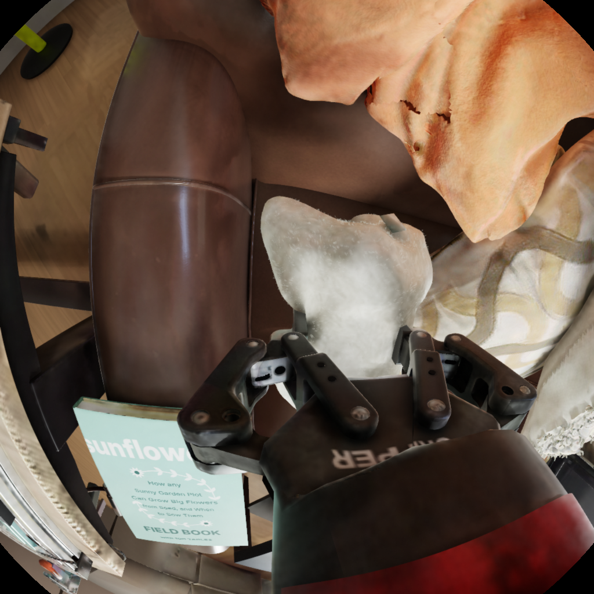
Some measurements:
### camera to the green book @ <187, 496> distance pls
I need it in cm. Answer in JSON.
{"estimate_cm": 20.6}

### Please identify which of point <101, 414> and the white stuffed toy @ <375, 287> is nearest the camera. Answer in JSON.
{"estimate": "white stuffed toy @ <375, 287>"}

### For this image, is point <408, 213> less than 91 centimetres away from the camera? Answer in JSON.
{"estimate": true}

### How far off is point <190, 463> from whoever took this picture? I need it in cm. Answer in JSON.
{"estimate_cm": 19.8}

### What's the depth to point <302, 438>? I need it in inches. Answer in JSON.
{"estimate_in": 2.8}

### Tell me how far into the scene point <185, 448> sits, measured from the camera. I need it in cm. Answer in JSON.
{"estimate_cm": 19.4}

